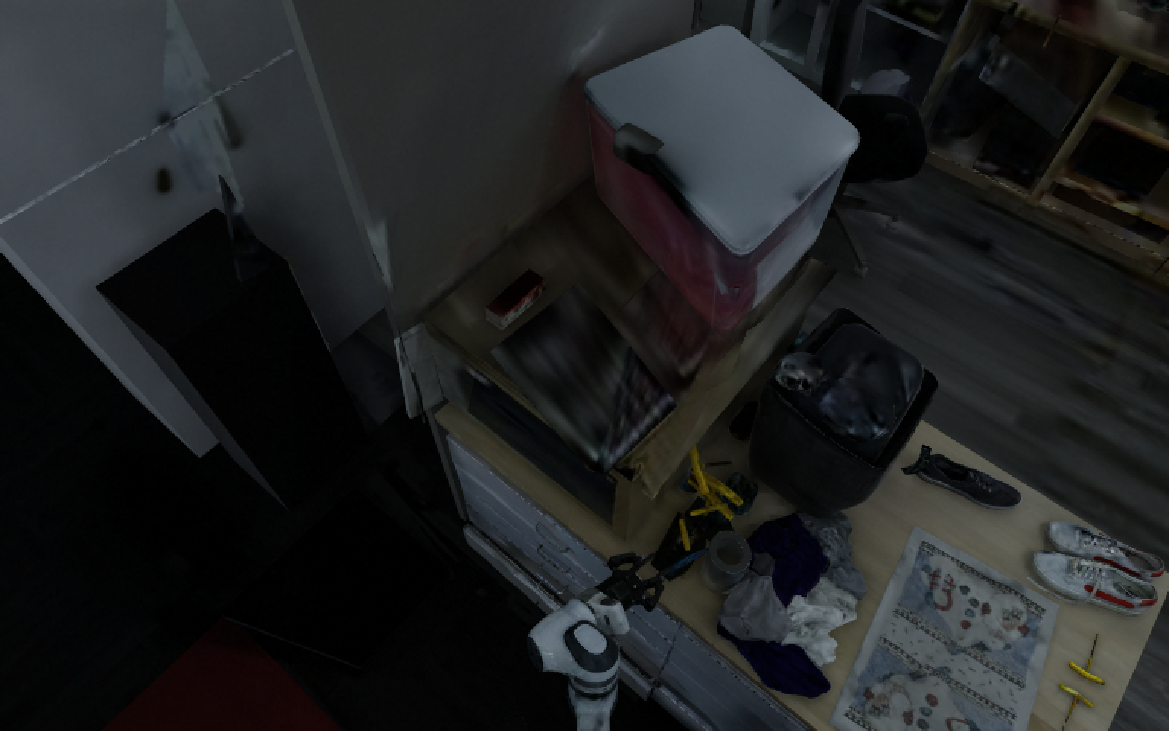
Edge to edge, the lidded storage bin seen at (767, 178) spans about 61 centimeters.
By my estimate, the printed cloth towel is 174 centimeters from the camera.
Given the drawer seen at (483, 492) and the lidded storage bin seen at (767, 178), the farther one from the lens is the drawer.
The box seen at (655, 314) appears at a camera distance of 179 centimeters.
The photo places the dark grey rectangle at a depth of 166 centimeters.
